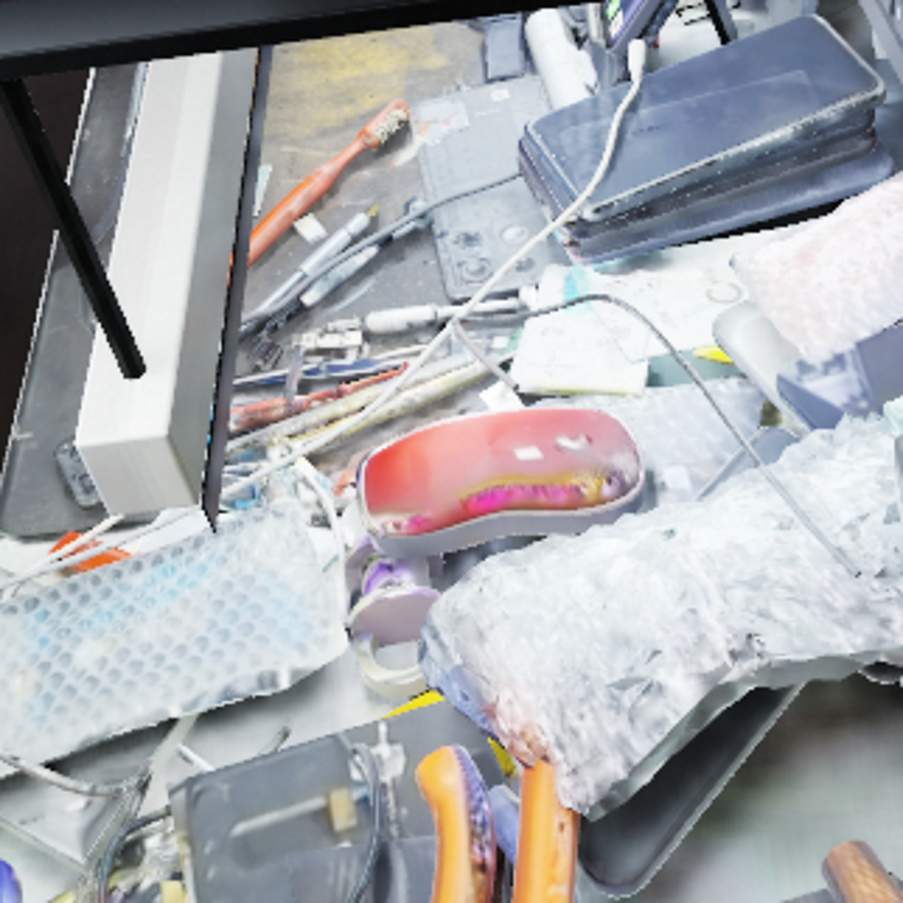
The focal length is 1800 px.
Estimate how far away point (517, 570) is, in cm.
63.5
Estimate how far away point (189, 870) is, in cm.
63.4
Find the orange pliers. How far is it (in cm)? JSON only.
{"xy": [452, 795], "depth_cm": 58.7}
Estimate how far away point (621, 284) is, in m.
0.829
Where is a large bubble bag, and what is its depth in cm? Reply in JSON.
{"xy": [545, 652], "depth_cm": 60.4}
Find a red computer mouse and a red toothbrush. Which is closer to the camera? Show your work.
Red computer mouse: at (514, 480), depth ≈ 71.3 cm
Red toothbrush: at (270, 225), depth ≈ 90.4 cm
Depths: 71.3 < 90.4
Answer: red computer mouse
